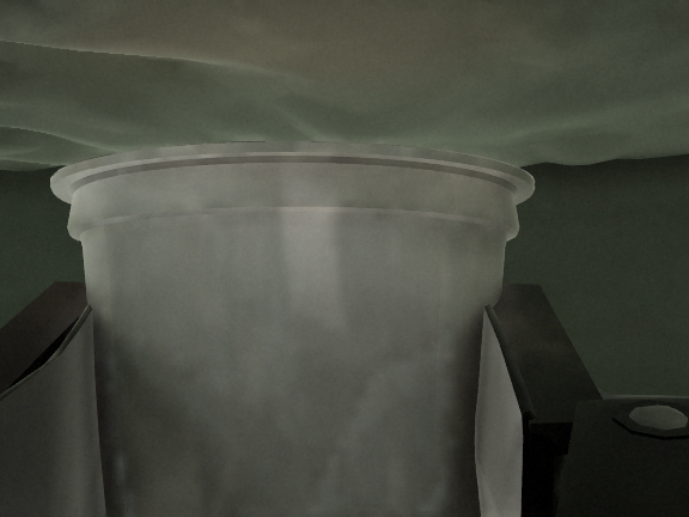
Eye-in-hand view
1. From this vantage point, how far off is the point at x=235, y=119? Use millimeters.
165 millimeters.
2. camera to the point at x=653, y=131 distance pls
Use millimeters.
183 millimeters.
3. Is the point at x=40, y=472 at less than 60 millimeters from the camera? (Y/N)
N.
4. Distance from the point at x=40, y=472 to the point at x=573, y=178? Use millimeters.
162 millimeters.
5. The point at x=239, y=78 is how far from the camera? Use millimeters.
129 millimeters.
6. Between the point at x=573, y=178 and the point at x=652, y=83, which is further from where the shot was taken?
The point at x=573, y=178.
7. Checking: how far is the point at x=653, y=131 from the point at x=652, y=83? Use millimeters.
53 millimeters.
